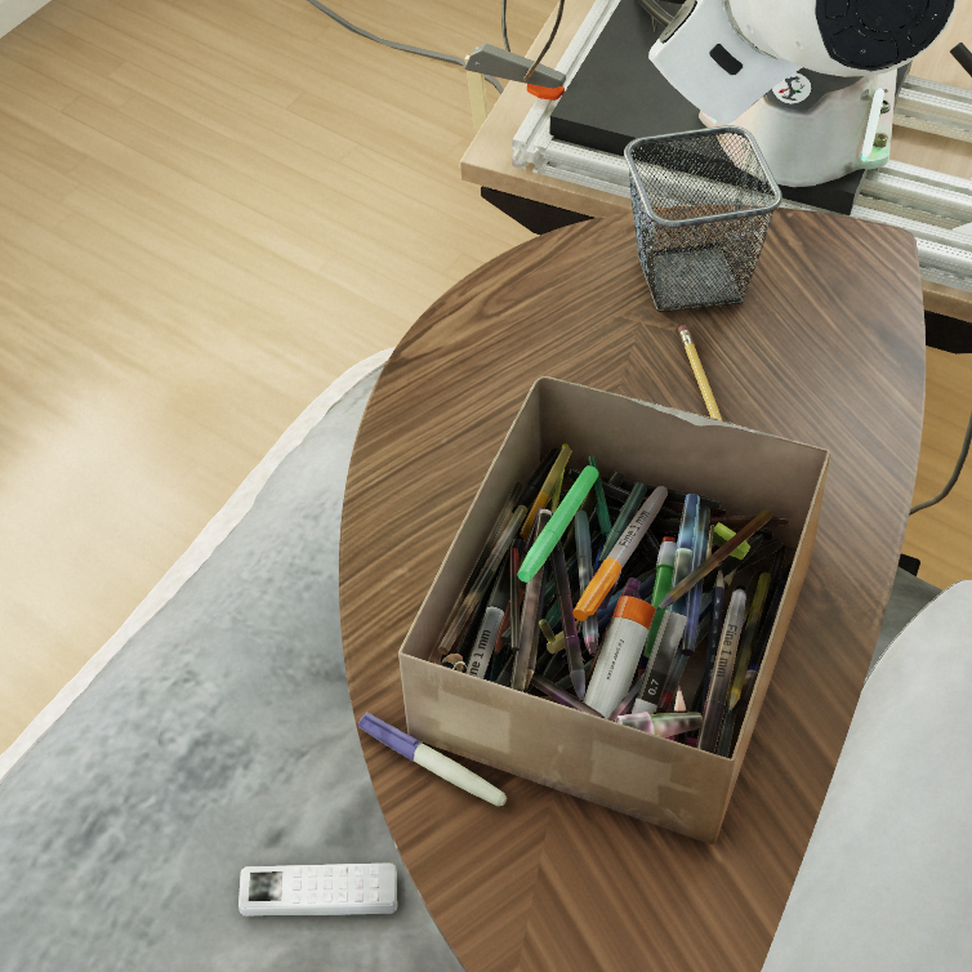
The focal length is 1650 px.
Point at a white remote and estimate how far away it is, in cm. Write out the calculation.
Location: (312, 892)
Edges: (239, 890), (396, 888)
Size in pixels = √((396 − 239)² + (890 − 888)²) = 157 px
Real size ≈ 14.1 cm
Distance from the camera = focal length × real size / size in pixels = 1650 × 14.1 / 157 = 148.2 cm
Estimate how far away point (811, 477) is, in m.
1.06
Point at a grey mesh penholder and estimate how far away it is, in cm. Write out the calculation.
Location: (681, 281)
Edges: (696, 129), (721, 305)
Size in pixels = √((721 − 696)² + (305 − 129)²) = 178 px
Real size ≈ 13.7 cm
Distance from the camera = focal length × real size / size in pixels = 1650 × 13.7 / 178 = 127.0 cm
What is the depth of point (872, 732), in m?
1.40
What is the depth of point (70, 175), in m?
2.81
